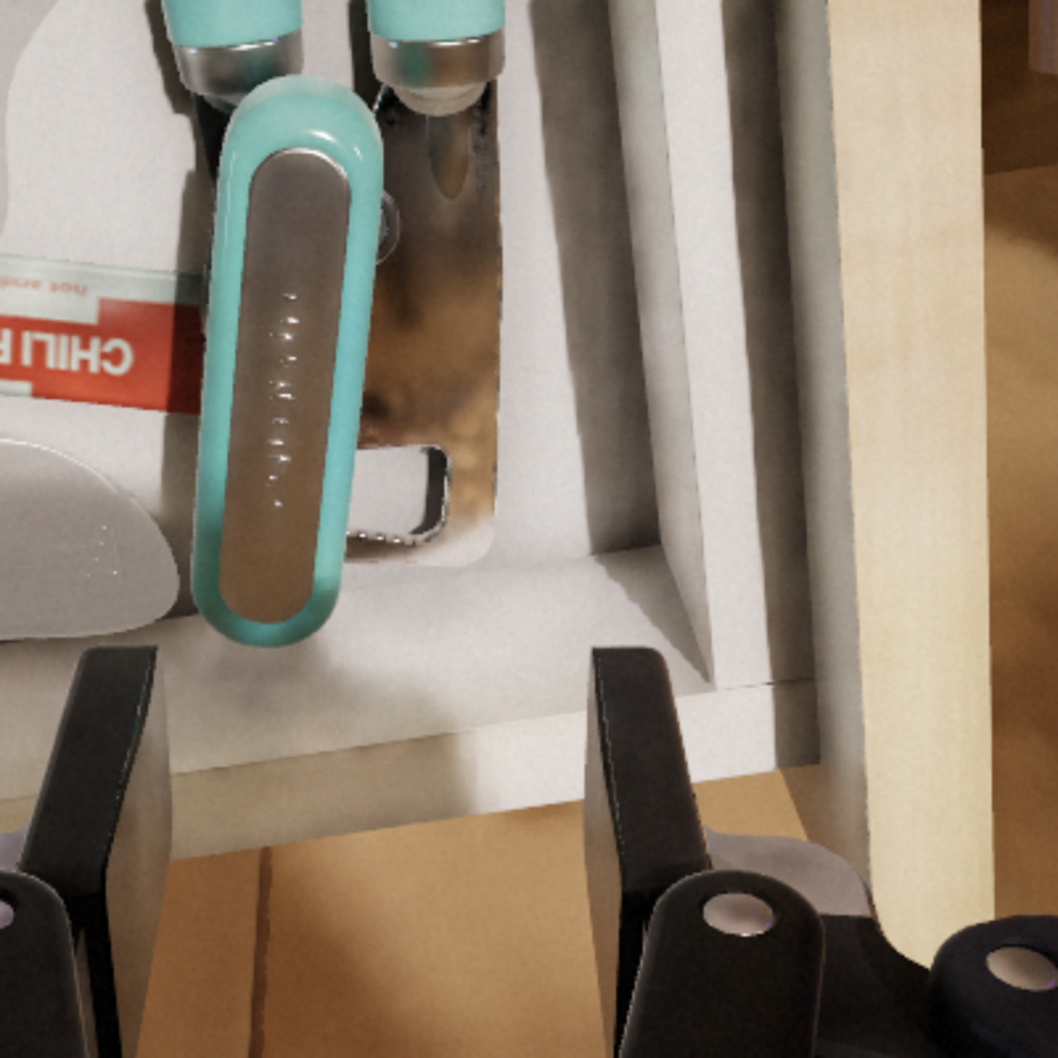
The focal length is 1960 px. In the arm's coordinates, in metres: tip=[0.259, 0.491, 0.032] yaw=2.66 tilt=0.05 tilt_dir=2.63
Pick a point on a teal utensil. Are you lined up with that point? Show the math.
Teal utensil: at (329, 255)
Spot straight below the gripper: (361, 310)
Error right in the picture ≈ -0.004 m
Error up in the picture ≈ 0.008 m
Picture right, in the arm's axes = (cos(yaw), sin(yaw)) = (cos(2.66), sin(2.66)) = (-0.886, 0.463)
Picture up, in the arm's axes = (-sin(yaw), cos(yaw)) = (-0.463, -0.886)
Move = error right · picture right + error up · picture up = -0.004 · (-0.886, 0.463) + 0.008 · (-0.463, -0.886) = (0.000, -0.009) m
Goal = tip + move = (0.259, 0.491) + (0.000, -0.009) = (0.259, 0.482) m
Distance to move = √(0.000² + (-0.009)²) = 0.009 m
Lined up (within 0.02 m)? 0.009 < 0.02, so yes
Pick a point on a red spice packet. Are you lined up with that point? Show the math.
Red spice packet: at (43, 339)
Spot straight below the gripper: (361, 310)
Error right in the picture ≈ -0.052 m
Error up in the picture ≈ -0.019 m
Picture right, in the arm's axes = (cos(yaw), sin(yaw)) = (cos(2.66), sin(2.66)) = (-0.886, 0.463)
Picture up, in the arm's axes = (-sin(yaw), cos(yaw)) = (-0.463, -0.886)
Move = error right · picture right + error up · picture up = -0.052 · (-0.886, 0.463) + (-0.019) · (-0.463, -0.886) = (0.055, -0.007) m
Goal = tip + move = (0.259, 0.491) + (0.055, -0.007) = (0.314, 0.484) m
Distance to move = √(0.055² + (-0.007)²) = 0.055 m
Lined up (within 0.02 m)? 0.055 ≥ 0.02, so no
